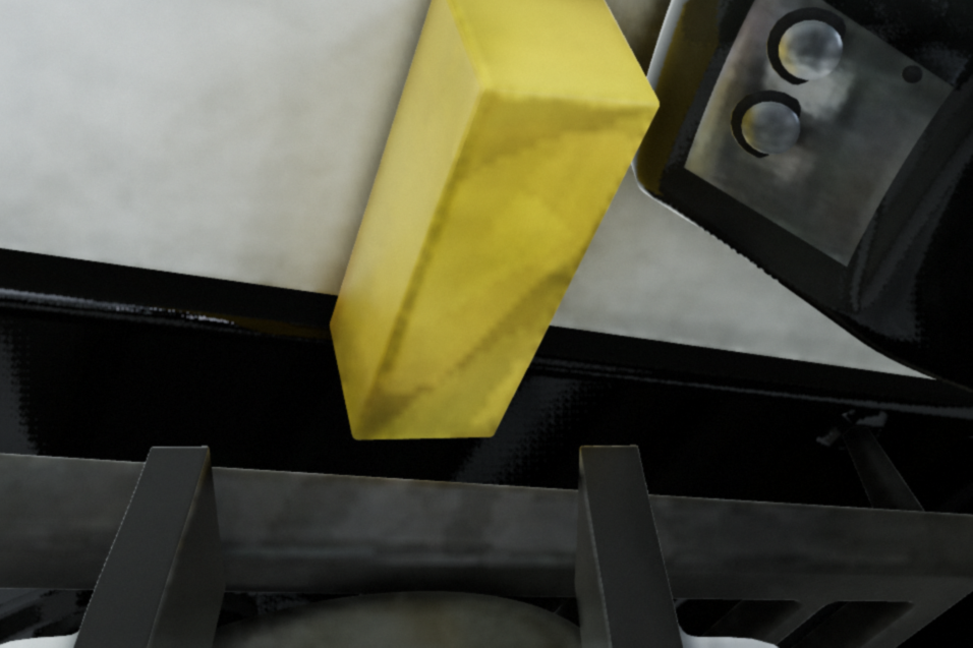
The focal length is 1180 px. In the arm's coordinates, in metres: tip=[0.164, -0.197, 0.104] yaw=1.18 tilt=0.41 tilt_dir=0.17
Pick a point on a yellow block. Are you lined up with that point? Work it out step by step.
Yellow block: at (537, 119)
Where the gripper would land: (316, 141)
Offset right in the image ≈ 0.028 m
Offset up in the image ≈ 0.022 m
Image right, in the arm's axes = (cos(yaw), sin(yaw)) = (cos(1.18), sin(1.18)) = (0.381, 0.925)
Image up, in the arm's axes = (-sin(yaw), cos(yaw)) = (-0.925, 0.381)
Move = offset right · image right + offset up · image up = 0.028 · (0.381, 0.925) + 0.022 · (-0.925, 0.381) = (-0.010, 0.034) m
Goal = tip + move = (0.164, -0.197) + (-0.010, 0.034) = (0.154, -0.163) m
Length of the move = √((-0.010)² + 0.034²) = 0.035 m
Lined up (within 0.02 m)? 0.035 ≥ 0.02, so no
